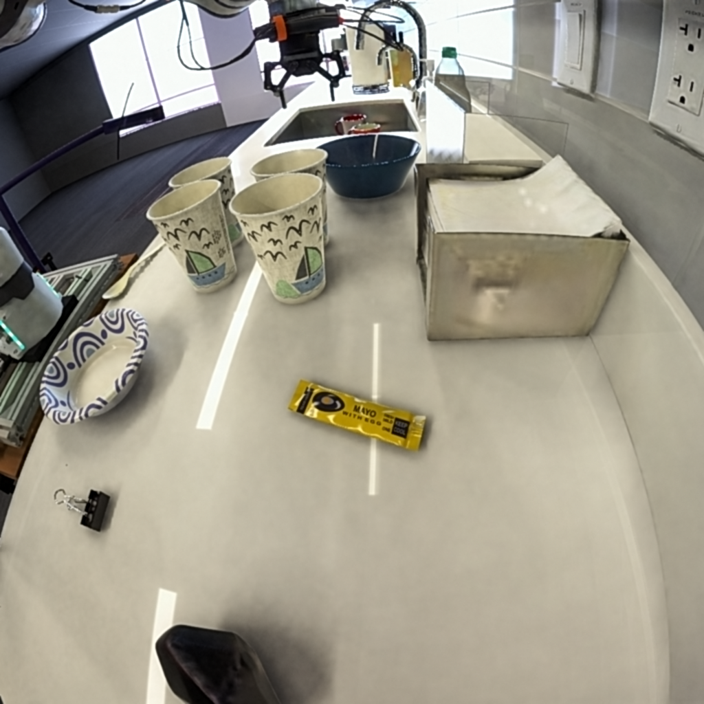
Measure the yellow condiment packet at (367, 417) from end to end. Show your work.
Physical size ≈ 10.4 cm
Edge pixels: (293, 396), (422, 434)
Size in the image = sqrt((422 - 293)^2 + (434 - 396)^2) = 134 px
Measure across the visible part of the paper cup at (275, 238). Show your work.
Physical size ≈ 7.2 cm
Edge pixels: (246, 239), (323, 238)
Size in the image = sqrt((323 - 246)^2 + (239 - 238)^2) = 77 px
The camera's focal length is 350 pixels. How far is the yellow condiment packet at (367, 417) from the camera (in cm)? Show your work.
Depth = focal length * physical size / size in the image = 350 * 10.4 / 134 = 27.2 cm
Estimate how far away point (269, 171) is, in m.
0.384
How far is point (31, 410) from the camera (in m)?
0.456
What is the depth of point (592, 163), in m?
0.260
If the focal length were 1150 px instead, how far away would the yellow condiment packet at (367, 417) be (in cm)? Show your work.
Depth = focal length * physical size / size in the image = 1150 * 10.4 / 134 = 89.3 cm
